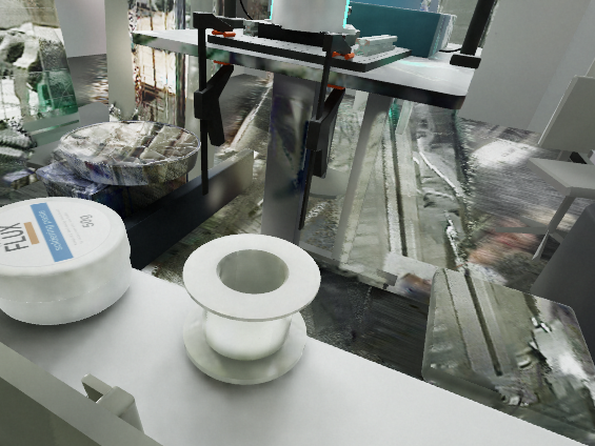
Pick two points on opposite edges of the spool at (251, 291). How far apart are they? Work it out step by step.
Physical size ≈ 6.3 cm
Edge pixels: (251, 233), (251, 384)
Apparent size = 384 − 233 = 151 px
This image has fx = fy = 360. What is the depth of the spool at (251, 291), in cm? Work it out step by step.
Depth = focal length × physical size ÷ apparent size = 360 × 6.3 ÷ 151 = 15.0 cm
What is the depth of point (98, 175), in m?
1.498
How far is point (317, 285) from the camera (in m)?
0.136
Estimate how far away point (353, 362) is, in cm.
15.1
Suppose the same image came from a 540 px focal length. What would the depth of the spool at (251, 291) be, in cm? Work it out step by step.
Depth = focal length × physical size ÷ apparent size = 540 × 6.3 ÷ 151 = 22.5 cm
